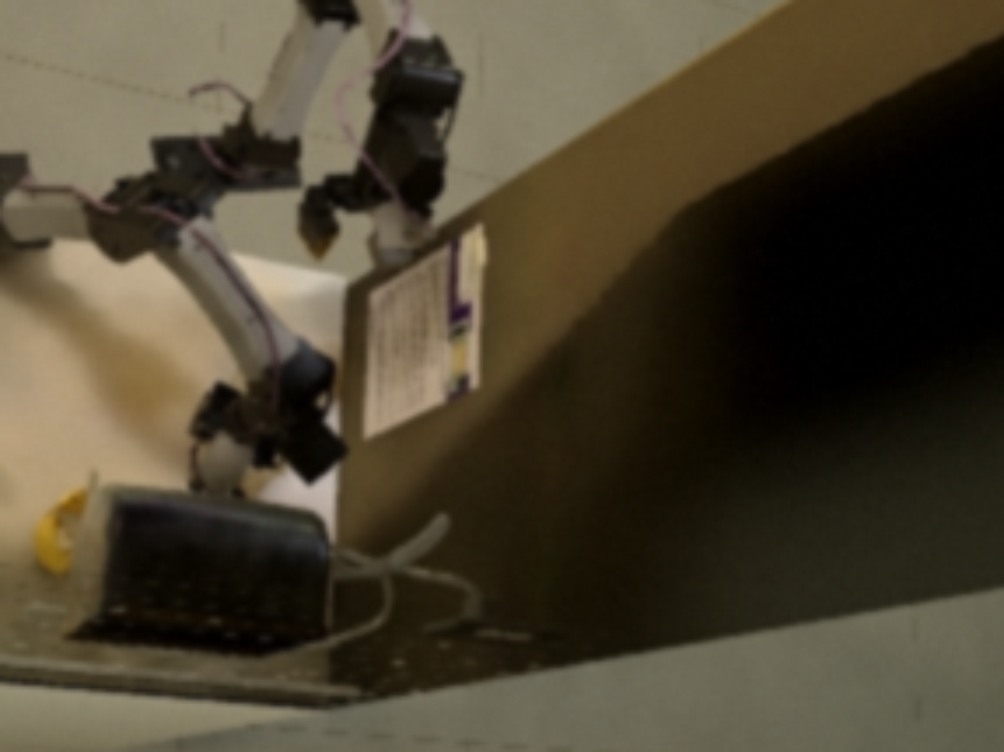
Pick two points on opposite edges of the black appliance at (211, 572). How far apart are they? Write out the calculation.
Physical size ~ 25.0 cm
Endpoints: (74, 559), (328, 583)
Size in the image = sqrt((328 - 74)**2 + (583 - 559)**2) = 255 px
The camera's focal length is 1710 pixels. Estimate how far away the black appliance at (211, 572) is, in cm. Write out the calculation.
Depth = focal length * physical size / size in the image = 1710 * 25.0 / 255 = 167.6 cm
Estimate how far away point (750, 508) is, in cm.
153.4
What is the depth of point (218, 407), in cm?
200.7
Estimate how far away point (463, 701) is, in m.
3.369
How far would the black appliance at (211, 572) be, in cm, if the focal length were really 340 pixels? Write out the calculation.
Depth = focal length * physical size / size in the image = 340 * 25.0 / 255 = 33.3 cm
